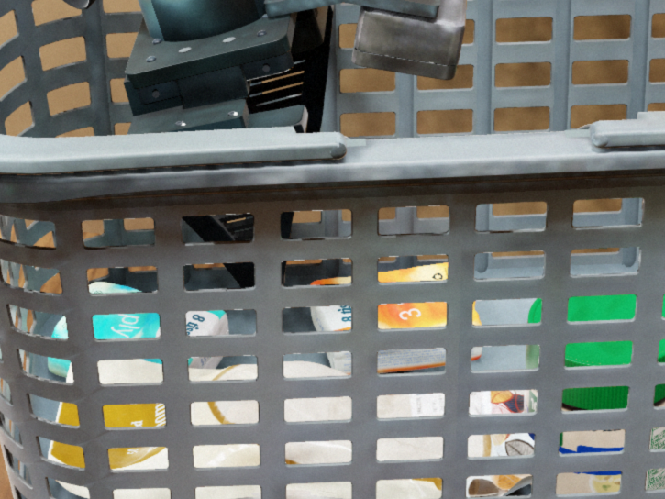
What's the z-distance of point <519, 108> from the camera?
133.4 centimetres
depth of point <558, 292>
101.6 centimetres
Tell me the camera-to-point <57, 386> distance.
103.7 centimetres
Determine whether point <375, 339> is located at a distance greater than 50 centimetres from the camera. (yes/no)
yes
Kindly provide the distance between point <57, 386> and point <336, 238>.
12.8 centimetres
